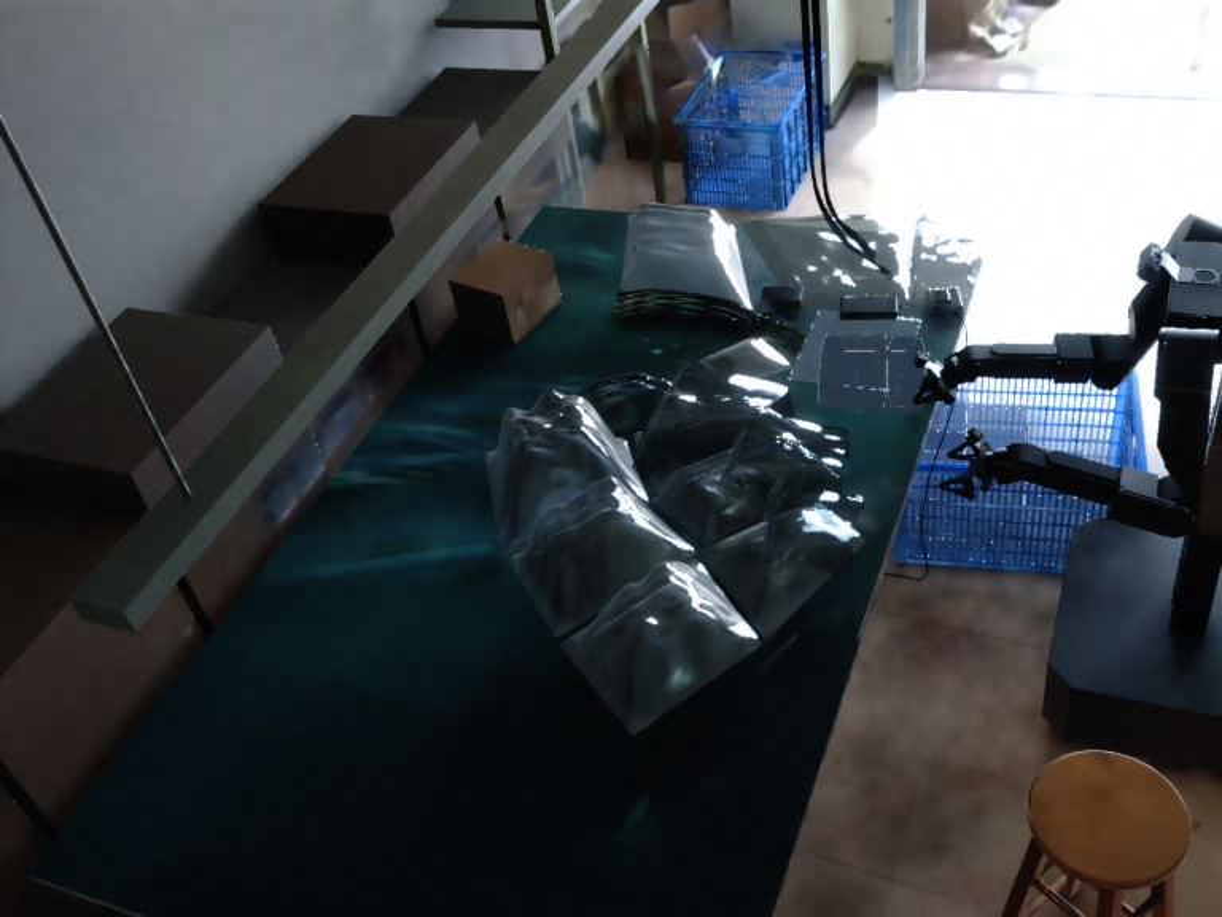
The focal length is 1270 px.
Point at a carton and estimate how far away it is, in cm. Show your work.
Position in the image: (521, 295)
Opposite edges: (461, 329), (551, 253)
Size in the image = √((551 - 461)² + (329 - 253)²) = 118 px
True size ≈ 34.4 cm
Distance from the camera = focal length × true size / size in the image = 1270 × 34.4 / 118 = 370.2 cm
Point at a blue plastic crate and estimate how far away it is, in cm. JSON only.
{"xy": [922, 470], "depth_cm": 348.4}
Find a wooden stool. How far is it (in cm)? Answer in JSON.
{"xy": [1135, 812], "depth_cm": 241.1}
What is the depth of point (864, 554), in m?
2.796
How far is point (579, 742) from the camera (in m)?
2.532
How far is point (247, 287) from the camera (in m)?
3.615
